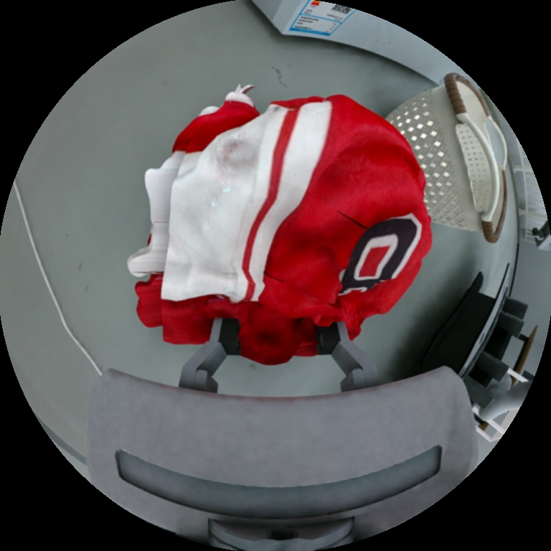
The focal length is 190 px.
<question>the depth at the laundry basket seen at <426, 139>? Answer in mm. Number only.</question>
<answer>132</answer>
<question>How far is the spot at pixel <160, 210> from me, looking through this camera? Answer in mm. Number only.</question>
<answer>88</answer>
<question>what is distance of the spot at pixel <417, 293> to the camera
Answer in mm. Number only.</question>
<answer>318</answer>
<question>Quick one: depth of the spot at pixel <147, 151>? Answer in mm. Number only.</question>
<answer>141</answer>
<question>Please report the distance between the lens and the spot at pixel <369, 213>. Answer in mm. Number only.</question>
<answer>61</answer>
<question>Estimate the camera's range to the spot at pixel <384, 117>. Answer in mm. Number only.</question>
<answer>202</answer>
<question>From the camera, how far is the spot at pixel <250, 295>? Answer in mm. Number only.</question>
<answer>89</answer>
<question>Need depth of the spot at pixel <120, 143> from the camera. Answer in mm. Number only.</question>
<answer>127</answer>
